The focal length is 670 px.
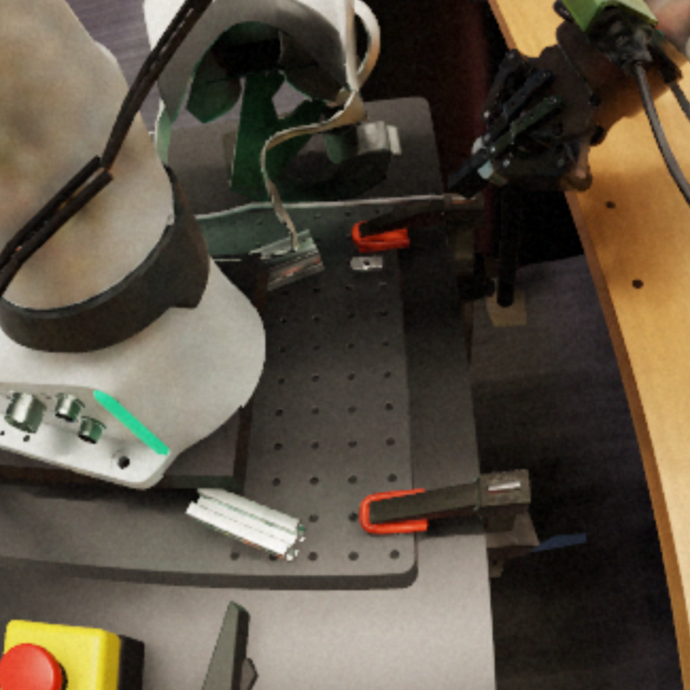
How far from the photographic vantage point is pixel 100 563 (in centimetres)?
41.9

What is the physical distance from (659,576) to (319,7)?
1.155 meters

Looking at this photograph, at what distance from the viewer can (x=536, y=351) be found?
1413 mm

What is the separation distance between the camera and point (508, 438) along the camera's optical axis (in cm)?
132.1

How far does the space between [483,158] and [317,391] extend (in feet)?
0.648

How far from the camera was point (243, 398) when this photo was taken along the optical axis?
0.412 metres

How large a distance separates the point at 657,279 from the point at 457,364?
0.167 meters

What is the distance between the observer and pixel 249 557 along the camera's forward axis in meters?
0.411

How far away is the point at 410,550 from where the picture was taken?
1.309ft

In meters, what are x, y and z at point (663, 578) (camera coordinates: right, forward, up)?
(0.602, 1.117, -0.453)

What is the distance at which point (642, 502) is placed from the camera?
1.202 metres

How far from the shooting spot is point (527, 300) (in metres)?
1.483

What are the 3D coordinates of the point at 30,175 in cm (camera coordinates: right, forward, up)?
(-11.9, 22.6, 6.3)

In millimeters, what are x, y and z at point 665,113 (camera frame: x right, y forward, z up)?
(308, 554, 212)

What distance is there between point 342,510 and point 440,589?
0.080 meters

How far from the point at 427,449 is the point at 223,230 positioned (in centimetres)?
26.0

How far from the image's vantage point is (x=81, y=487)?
1.482ft
